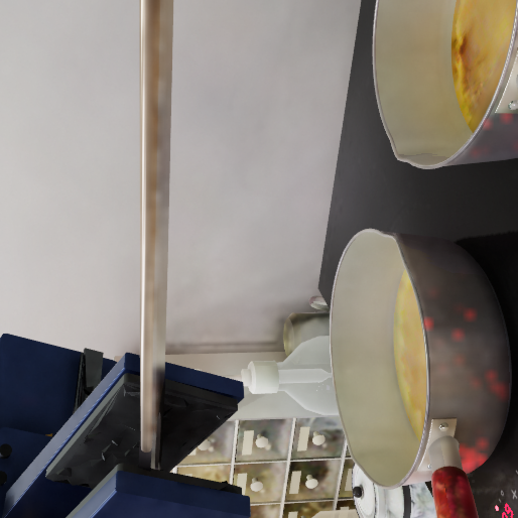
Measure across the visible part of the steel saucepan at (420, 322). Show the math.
Real size ≈ 19.7 cm
Edges: (420, 236), (420, 482)
Size in pixels = 482 − 236 = 246 px
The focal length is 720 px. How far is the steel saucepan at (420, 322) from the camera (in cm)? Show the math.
Depth = focal length × real size / size in pixels = 720 × 19.7 / 246 = 57.7 cm
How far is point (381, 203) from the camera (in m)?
0.827
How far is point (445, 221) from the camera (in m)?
0.676
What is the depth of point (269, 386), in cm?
93.8
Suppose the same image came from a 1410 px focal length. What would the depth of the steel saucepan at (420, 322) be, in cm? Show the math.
Depth = focal length × real size / size in pixels = 1410 × 19.7 / 246 = 112.9 cm
